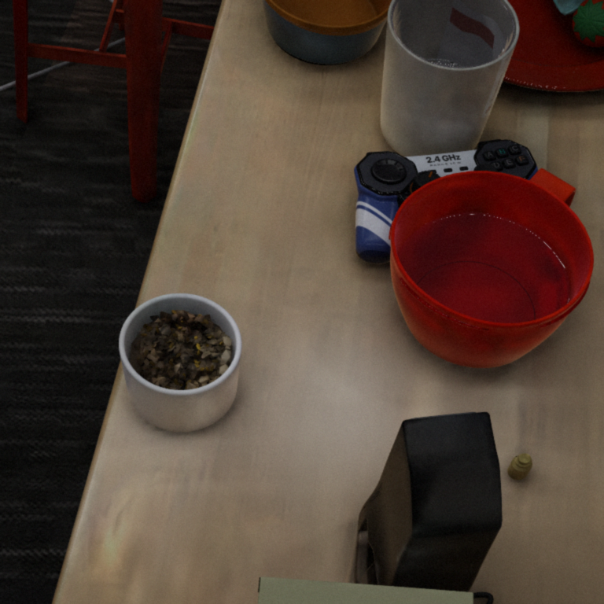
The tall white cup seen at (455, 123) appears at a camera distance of 1.05 meters.
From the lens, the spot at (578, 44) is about 1.18 meters away.
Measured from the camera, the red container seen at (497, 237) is 1.01 meters away.
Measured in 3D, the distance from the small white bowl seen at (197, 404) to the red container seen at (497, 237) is 0.26 meters.
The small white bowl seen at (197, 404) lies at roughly 0.91 meters from the camera.
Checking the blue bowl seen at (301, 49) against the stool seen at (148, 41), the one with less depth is the blue bowl.
